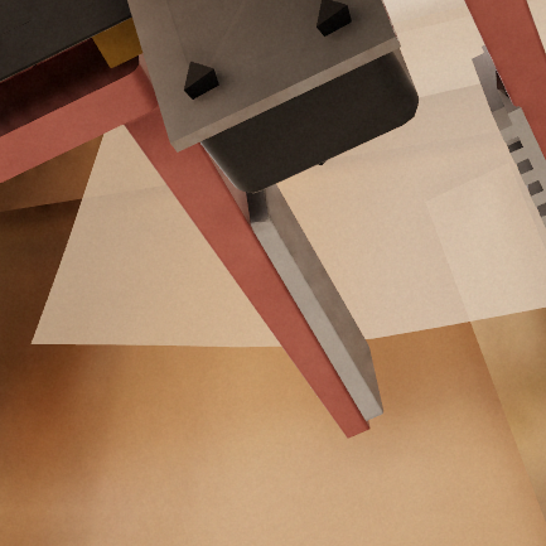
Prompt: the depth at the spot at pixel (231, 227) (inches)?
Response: 10.7

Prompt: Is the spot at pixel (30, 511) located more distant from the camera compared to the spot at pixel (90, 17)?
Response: Yes.

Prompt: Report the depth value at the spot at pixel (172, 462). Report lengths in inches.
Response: 14.8

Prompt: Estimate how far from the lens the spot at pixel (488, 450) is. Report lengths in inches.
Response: 13.6

